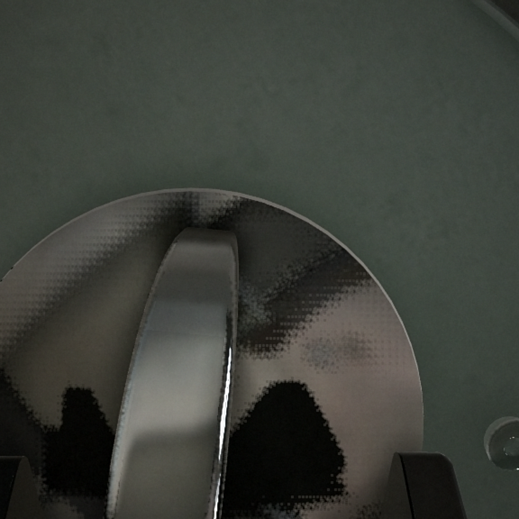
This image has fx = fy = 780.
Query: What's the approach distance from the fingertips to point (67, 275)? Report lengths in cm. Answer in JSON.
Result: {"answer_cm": 2.5}
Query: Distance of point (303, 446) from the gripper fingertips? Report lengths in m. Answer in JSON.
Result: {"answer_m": 0.019}
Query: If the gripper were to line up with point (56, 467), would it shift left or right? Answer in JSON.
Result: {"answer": "left"}
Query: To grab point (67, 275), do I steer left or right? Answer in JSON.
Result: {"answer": "left"}
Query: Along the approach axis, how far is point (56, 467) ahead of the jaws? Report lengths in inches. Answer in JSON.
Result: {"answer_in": 0.4}
